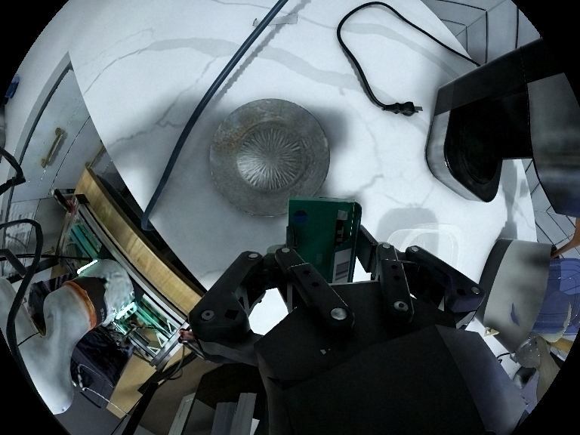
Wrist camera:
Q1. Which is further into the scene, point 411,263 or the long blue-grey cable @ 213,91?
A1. The long blue-grey cable @ 213,91

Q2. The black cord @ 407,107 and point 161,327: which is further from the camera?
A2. Point 161,327

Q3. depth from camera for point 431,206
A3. Roughly 0.265 m

